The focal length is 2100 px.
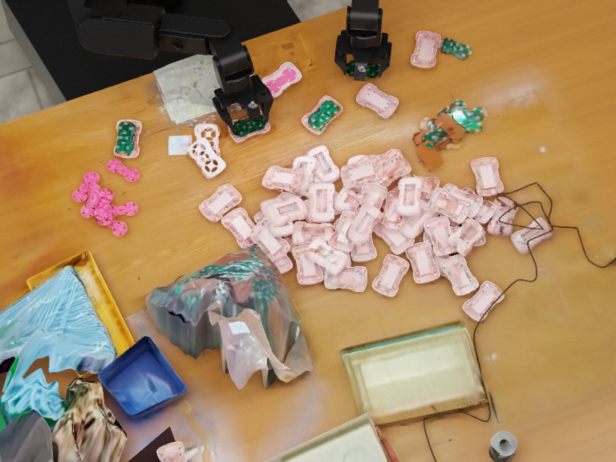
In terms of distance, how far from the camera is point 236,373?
415.8cm

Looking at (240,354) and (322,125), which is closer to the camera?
(240,354)

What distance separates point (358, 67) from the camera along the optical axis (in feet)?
14.546

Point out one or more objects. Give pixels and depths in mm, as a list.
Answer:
- paper slip (182, 146): 4541 mm
- heaped housing (270, 181): 4472 mm

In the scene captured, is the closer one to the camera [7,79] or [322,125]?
[322,125]

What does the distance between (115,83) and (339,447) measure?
53.13 inches

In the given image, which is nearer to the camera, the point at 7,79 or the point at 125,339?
the point at 125,339

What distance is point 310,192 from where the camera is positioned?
445.1 cm

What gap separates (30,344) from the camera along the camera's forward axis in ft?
13.847

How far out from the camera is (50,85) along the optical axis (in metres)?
5.285

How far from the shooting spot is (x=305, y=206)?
446.6 cm

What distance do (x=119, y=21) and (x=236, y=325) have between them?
2.311 feet

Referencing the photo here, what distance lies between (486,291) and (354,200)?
0.341 meters

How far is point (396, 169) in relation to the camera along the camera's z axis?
175.89 inches

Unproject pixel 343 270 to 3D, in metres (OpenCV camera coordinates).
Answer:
(0.075, 0.083, 4.406)

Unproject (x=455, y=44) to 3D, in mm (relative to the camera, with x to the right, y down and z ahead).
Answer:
(325, -412, 4630)

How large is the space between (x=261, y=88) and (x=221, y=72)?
104 mm

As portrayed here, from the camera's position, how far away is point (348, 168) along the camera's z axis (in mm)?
4476
